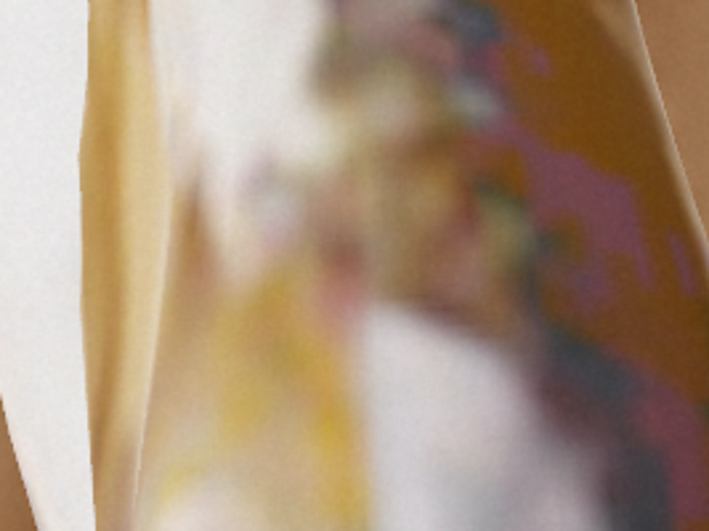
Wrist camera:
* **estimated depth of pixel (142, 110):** 0.086 m
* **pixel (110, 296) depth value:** 0.087 m
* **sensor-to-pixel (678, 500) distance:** 0.058 m
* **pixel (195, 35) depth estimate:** 0.075 m
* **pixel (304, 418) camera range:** 0.062 m
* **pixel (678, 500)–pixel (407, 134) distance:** 0.030 m
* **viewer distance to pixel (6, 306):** 0.124 m
